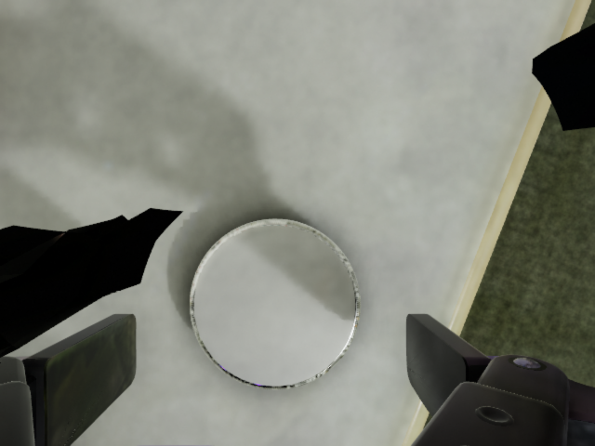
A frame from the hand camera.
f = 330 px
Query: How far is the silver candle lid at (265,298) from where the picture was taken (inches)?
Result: Depth: 4.7 inches.
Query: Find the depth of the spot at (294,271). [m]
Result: Roughly 0.119 metres.
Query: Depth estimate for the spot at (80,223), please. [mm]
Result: I'd say 133 millimetres.
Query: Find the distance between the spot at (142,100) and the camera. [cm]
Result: Its depth is about 13.3 centimetres.
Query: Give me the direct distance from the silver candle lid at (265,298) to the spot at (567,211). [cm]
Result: Roughly 66.8 centimetres in a straight line.
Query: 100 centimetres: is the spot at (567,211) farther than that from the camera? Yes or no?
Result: no
